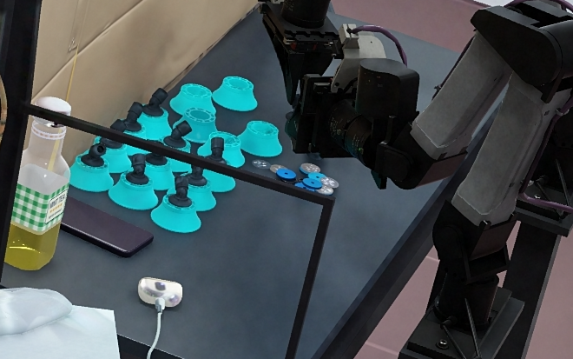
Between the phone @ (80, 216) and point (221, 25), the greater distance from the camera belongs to point (221, 25).
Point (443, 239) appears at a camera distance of 3.15 m.
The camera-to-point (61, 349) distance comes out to 2.92 m.
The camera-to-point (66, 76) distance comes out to 3.29 m.
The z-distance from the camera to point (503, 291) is 3.29 m.
